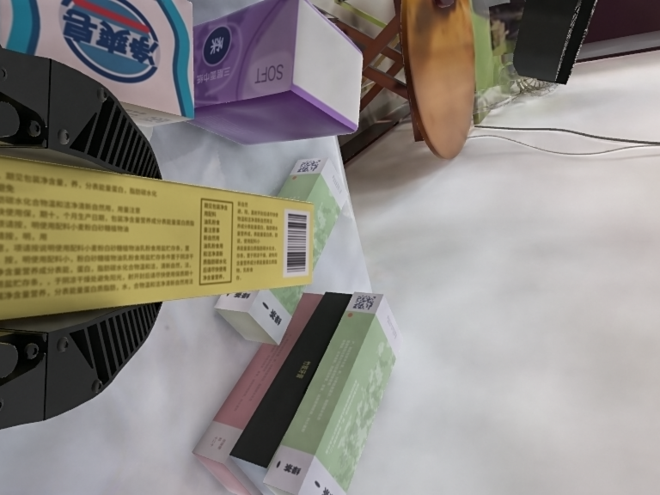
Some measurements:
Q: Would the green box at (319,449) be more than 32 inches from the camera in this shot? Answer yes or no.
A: no
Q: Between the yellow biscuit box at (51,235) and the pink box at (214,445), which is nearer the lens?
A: yellow biscuit box
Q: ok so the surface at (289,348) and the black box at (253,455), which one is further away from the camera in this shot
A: surface at (289,348)
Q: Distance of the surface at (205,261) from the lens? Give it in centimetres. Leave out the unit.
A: 17.8
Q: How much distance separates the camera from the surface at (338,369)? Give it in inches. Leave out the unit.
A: 15.4
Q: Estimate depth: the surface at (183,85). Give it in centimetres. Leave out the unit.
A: 23.8
